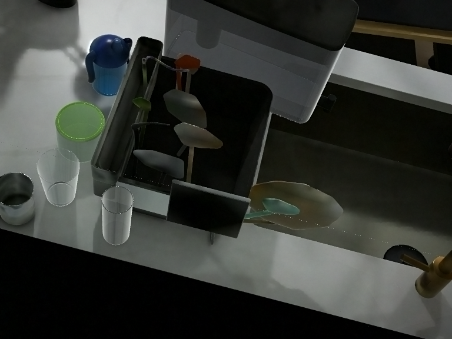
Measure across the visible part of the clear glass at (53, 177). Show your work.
Actual span ≈ 6.4 cm
Opposite edges: (40, 177), (77, 177)
Apparent span = 77 − 40 = 37 px
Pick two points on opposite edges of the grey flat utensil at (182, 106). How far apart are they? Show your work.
Actual span ≈ 7.6 cm
Opposite edges: (164, 100), (205, 114)
Apparent span = √((205 − 164)² + (114 − 100)²) = 43 px
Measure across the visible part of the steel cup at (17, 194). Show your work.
Actual span ≈ 9.5 cm
Opposite edges: (17, 172), (17, 224)
Apparent span = 224 − 172 = 52 px
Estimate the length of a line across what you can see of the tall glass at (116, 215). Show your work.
Actual span ≈ 4.9 cm
Opposite edges: (102, 215), (131, 215)
Apparent span = 131 − 102 = 29 px
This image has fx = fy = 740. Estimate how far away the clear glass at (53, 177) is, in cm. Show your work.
Distance from the camera = focal length × actual span / apparent span = 740 × 6.4 / 37 = 128.0 cm
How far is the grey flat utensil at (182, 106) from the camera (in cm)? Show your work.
Distance from the camera = focal length × actual span / apparent span = 740 × 7.6 / 43 = 130.8 cm
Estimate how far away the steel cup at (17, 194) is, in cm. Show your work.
Distance from the camera = focal length × actual span / apparent span = 740 × 9.5 / 52 = 135.2 cm
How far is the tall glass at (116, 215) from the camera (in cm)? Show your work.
Distance from the camera = focal length × actual span / apparent span = 740 × 4.9 / 29 = 125.0 cm
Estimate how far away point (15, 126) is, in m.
1.44
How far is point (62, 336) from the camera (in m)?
1.81
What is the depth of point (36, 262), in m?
1.46
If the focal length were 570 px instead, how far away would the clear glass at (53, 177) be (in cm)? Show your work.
Distance from the camera = focal length × actual span / apparent span = 570 × 6.4 / 37 = 98.6 cm
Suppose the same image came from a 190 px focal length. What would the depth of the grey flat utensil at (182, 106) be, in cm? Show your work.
Distance from the camera = focal length × actual span / apparent span = 190 × 7.6 / 43 = 33.6 cm
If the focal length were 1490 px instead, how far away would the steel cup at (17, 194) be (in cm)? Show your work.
Distance from the camera = focal length × actual span / apparent span = 1490 × 9.5 / 52 = 272.2 cm
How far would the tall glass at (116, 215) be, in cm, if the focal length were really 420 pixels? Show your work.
Distance from the camera = focal length × actual span / apparent span = 420 × 4.9 / 29 = 71.0 cm
